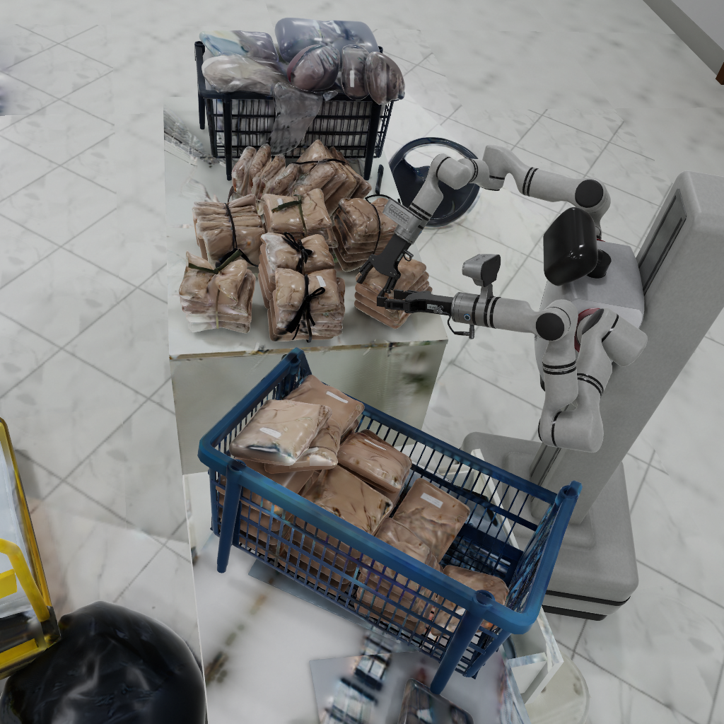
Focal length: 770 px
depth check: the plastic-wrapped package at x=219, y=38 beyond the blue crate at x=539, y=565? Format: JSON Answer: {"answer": true}
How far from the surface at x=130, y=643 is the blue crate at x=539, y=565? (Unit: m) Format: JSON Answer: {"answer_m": 1.34}
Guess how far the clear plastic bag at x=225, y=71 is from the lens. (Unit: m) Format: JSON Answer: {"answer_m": 2.07}
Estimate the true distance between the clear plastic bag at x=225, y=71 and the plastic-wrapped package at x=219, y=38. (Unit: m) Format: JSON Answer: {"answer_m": 0.16}
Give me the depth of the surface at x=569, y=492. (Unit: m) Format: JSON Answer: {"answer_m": 1.28}
